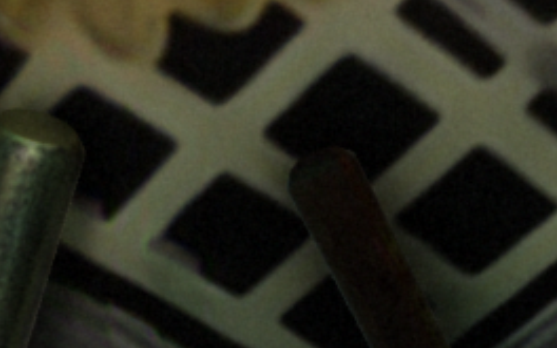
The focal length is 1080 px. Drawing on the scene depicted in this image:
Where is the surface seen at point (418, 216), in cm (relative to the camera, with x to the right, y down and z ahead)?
(1.8, 0.5, 13.6)

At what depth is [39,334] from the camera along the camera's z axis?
147mm

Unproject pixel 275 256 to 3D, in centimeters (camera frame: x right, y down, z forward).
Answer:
(0.0, 1.1, 13.9)

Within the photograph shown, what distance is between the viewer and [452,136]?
0.130 metres

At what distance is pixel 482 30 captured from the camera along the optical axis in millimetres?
123

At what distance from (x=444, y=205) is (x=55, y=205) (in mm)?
47

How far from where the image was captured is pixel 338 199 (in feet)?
0.407

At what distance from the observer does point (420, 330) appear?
0.133 metres

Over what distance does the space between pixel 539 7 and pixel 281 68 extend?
0.099ft

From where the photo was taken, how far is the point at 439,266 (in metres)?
0.139

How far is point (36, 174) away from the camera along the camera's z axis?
121 millimetres

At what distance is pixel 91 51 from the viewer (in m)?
0.127

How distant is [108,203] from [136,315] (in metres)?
0.018
